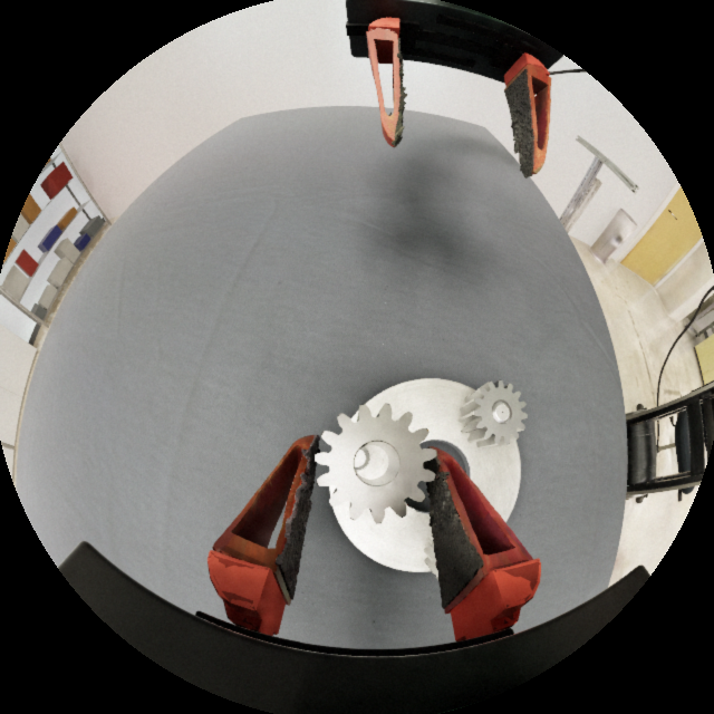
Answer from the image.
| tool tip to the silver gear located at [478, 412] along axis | 4.2 cm |
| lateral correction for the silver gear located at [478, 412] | 6.5 cm right |
